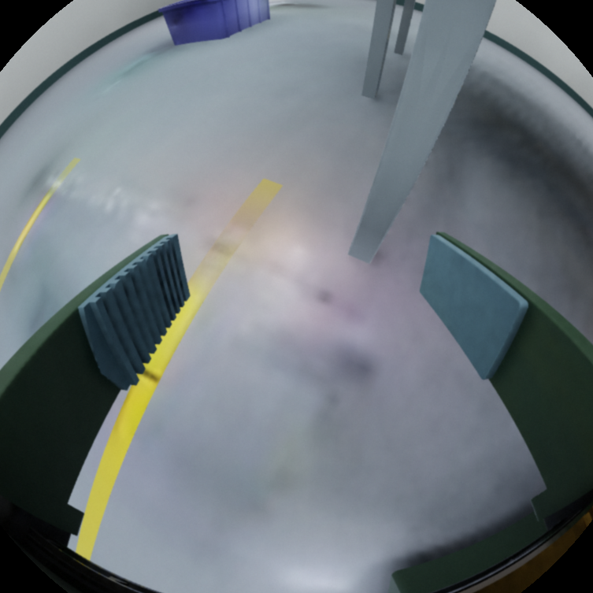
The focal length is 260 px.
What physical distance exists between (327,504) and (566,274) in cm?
80.8

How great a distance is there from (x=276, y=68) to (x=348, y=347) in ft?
3.217

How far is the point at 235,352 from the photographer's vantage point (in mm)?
388

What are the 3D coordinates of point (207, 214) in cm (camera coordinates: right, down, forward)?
(-17.5, -16.2, 46.7)

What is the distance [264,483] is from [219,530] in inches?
5.43

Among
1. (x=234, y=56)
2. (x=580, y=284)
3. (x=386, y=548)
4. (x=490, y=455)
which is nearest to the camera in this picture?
(x=386, y=548)

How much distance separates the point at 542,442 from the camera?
28mm

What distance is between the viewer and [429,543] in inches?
10.50

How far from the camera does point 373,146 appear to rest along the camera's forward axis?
0.523 m

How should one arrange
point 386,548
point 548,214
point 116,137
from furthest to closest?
point 116,137
point 548,214
point 386,548

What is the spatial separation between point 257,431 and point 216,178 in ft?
1.635

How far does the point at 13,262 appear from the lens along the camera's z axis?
0.464m

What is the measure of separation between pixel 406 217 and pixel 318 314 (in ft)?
0.873

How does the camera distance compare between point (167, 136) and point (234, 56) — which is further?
point (234, 56)

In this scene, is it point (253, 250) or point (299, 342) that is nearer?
point (299, 342)

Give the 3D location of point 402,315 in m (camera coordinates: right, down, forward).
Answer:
(0.176, 0.031, 0.401)

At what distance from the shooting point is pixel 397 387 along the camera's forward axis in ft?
1.201

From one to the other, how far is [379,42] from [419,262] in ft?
2.001

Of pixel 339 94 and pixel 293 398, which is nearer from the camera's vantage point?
pixel 293 398

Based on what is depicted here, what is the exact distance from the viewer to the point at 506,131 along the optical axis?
600mm

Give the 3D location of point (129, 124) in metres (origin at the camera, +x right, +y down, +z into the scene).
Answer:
(-0.576, -0.599, 0.610)

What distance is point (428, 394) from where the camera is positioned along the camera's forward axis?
36.0cm

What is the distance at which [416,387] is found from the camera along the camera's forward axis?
0.365 m
